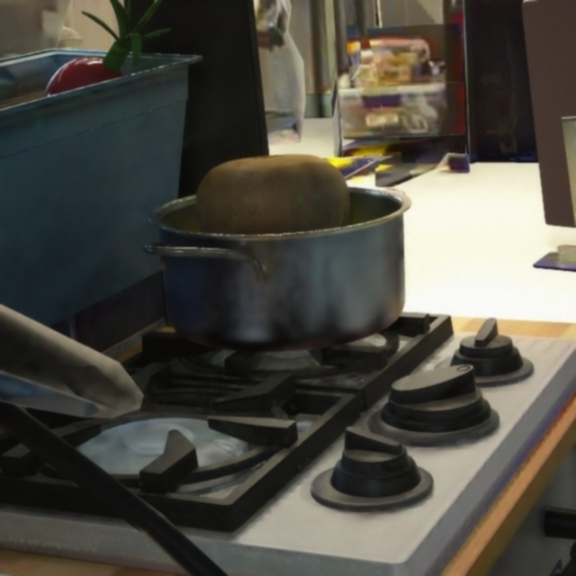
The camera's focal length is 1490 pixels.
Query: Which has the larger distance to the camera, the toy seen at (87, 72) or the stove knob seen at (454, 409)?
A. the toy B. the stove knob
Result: A
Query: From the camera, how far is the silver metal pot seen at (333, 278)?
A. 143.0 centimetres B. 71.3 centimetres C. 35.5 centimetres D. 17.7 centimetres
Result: B
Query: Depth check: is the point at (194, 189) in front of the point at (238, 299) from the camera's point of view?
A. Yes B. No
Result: B
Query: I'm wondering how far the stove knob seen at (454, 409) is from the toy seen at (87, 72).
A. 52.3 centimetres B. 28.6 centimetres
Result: B
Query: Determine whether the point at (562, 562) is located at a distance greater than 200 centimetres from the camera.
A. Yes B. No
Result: B
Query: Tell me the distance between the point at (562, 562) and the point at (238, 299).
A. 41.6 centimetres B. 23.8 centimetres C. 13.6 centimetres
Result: B
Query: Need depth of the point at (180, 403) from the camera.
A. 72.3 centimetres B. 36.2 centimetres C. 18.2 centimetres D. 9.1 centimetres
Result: A
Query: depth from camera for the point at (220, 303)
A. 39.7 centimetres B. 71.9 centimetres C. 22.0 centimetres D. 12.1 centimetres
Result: B
